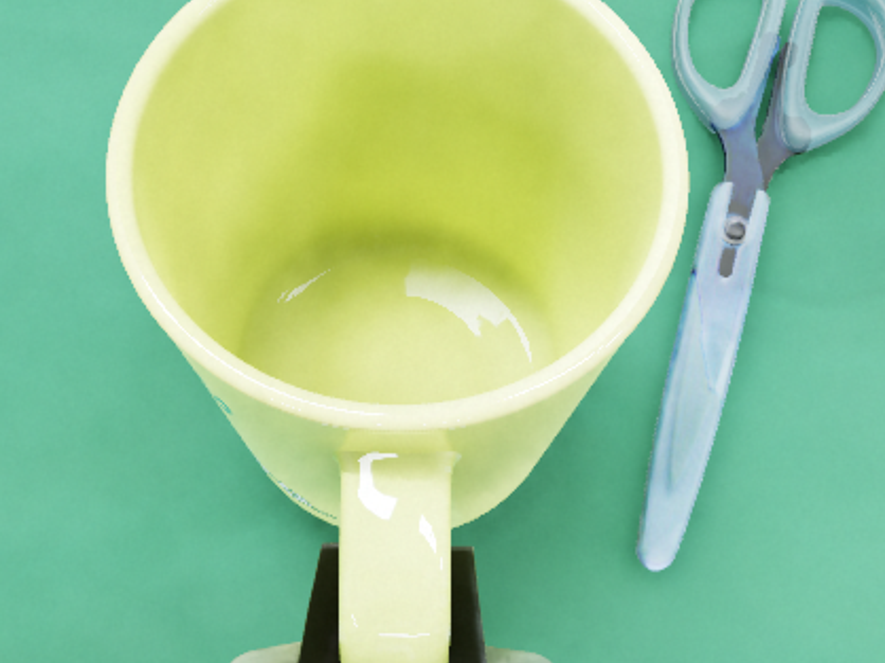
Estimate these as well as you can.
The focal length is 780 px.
Q: What's the lateral misalignment of the blue scissors near x=733, y=111 relative to the jaws?
A: 9.5 cm to the right
Q: Which vertical adjustment, up or down in the camera picture, aims the jaws straight at the blue scissors near x=733, y=111?
A: up
Q: Compute the distance along the gripper's forward axis from the finger tips to the blue scissors near x=733, y=111.
A: 12.1 cm
